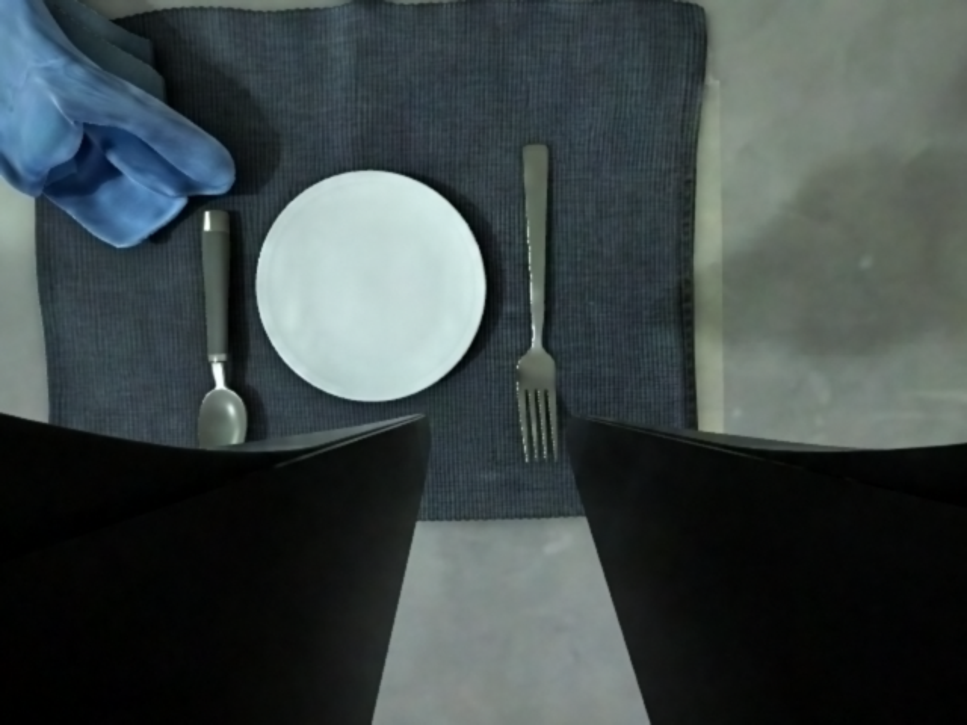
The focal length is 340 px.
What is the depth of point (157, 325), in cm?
22.4
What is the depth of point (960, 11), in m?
0.220
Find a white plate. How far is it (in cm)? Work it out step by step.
Pixel: (346, 319)
Endpoints: (256, 286), (486, 286)
Apparent size = 486 − 256 = 230 px
Real size ≈ 14.0 cm
Depth = focal length × real size ÷ apparent size = 340 × 14.0 ÷ 230 = 20.7 cm
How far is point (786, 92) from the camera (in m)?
0.222
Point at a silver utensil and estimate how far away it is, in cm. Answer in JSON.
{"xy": [225, 429], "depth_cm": 22.5}
